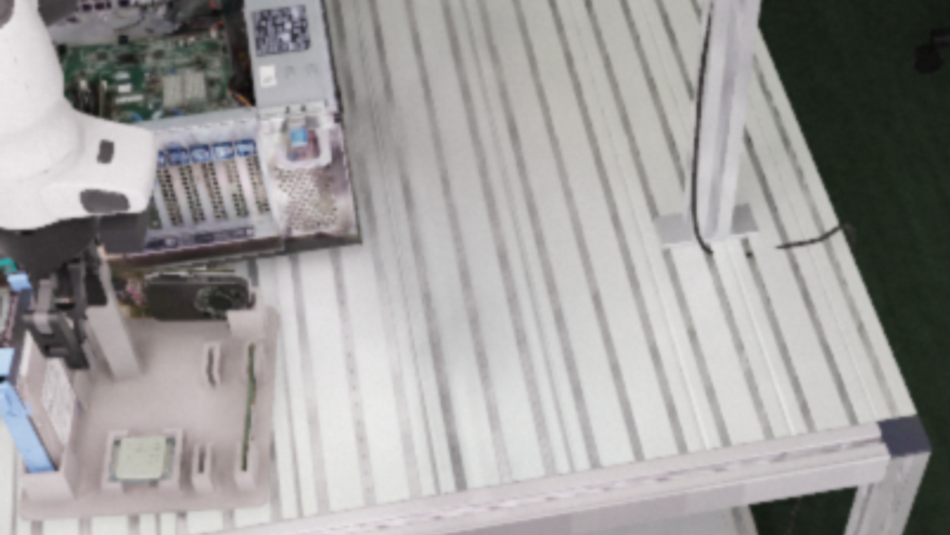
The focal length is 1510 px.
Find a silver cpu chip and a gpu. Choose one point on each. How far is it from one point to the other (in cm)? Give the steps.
Silver cpu chip: pixel (131, 455), depth ≈ 130.9 cm
Gpu: pixel (178, 294), depth ≈ 135.9 cm
Offset across the image ≈ 14.4 cm
Depth offset = 135.9 - 130.9 = 5.0 cm
Straight-line distance = √(offset across the image² + depth offset²) = √(14.4² + 5.0²) = 15.2 cm
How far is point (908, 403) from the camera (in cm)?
139.0
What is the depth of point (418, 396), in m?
1.381
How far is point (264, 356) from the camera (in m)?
1.389
